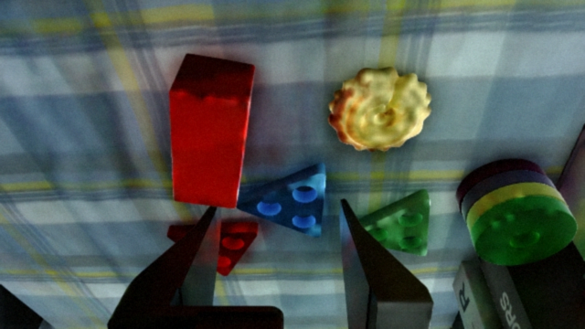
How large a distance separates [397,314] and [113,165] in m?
0.152

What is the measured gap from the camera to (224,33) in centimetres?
15.4

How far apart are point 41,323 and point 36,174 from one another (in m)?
0.400

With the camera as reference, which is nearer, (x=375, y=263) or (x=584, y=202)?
(x=375, y=263)

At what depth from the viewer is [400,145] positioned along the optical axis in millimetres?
186

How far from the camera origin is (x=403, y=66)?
0.538 feet

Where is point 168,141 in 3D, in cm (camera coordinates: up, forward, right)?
(1.1, 19.1, -5.9)

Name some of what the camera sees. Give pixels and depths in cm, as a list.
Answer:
- grey-purple round block (492, 185): 19.2 cm
- book (472, 301): 24.1 cm
- round baked good (387, 103): 16.6 cm
- red rectangular block (212, 130): 15.2 cm
- blue triangle block (295, 205): 21.2 cm
- green triangle block (419, 228): 22.4 cm

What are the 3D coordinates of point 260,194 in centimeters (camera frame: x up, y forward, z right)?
(-1.5, 20.9, -1.6)

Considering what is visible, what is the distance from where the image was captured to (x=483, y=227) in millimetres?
185

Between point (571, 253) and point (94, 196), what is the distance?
26.3 cm

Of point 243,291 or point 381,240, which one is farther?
point 243,291

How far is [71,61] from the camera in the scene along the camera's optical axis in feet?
0.534

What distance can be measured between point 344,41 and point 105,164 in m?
0.134

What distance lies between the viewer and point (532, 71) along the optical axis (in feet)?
0.536

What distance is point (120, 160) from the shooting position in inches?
7.97

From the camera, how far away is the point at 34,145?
0.196 m

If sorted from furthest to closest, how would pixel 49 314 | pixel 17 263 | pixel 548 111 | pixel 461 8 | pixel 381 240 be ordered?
1. pixel 49 314
2. pixel 17 263
3. pixel 381 240
4. pixel 548 111
5. pixel 461 8
